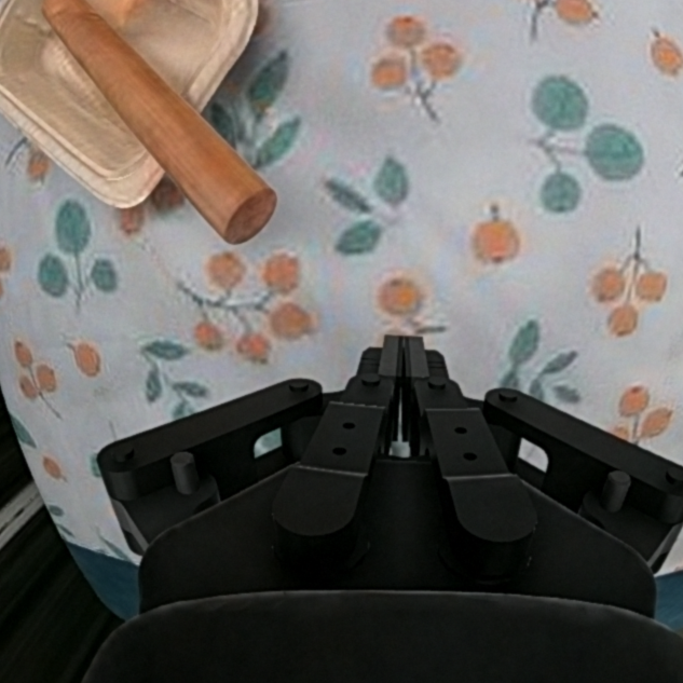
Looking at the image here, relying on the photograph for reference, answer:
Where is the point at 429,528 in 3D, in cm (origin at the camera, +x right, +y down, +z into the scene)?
(1.4, 3.1, 6.7)

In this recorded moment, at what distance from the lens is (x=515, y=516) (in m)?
0.057

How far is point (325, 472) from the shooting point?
6.9 centimetres

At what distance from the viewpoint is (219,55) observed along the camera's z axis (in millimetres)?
160

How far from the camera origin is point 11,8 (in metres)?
0.161

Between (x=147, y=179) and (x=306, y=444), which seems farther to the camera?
(x=147, y=179)

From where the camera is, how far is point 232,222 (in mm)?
145

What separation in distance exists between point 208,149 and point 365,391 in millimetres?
103

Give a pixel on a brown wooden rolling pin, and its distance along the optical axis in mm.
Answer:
(112, 62), 151 mm

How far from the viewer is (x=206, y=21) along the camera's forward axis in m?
0.184

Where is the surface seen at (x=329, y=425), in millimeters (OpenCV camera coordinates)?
(-3, 17, 87)

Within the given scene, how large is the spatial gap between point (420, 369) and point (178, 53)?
0.689 ft

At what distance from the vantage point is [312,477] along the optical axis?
67 millimetres

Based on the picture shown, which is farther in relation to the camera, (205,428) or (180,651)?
(205,428)

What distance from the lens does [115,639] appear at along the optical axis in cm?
3.1

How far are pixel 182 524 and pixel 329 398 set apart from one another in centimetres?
5.8

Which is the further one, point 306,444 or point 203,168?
point 203,168
